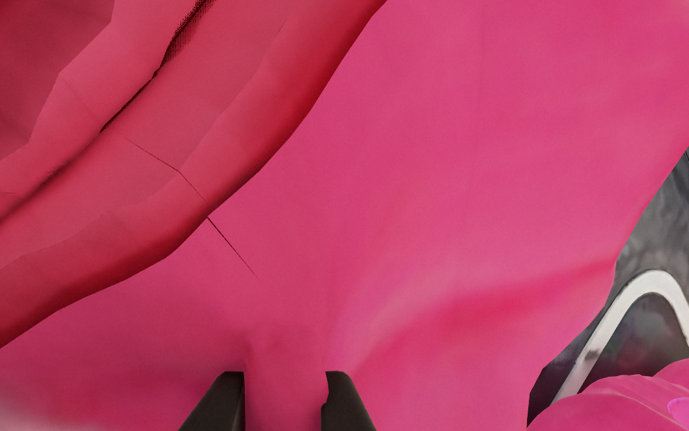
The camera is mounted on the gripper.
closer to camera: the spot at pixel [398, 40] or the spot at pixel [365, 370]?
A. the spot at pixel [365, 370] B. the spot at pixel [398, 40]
B
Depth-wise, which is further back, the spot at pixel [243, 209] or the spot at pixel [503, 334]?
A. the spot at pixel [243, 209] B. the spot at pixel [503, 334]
B
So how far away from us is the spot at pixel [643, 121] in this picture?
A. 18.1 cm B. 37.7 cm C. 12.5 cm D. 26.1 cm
C
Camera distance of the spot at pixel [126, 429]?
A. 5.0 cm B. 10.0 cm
B
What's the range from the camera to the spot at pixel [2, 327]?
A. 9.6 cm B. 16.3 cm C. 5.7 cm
A
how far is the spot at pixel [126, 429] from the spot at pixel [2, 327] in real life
2.1 cm.
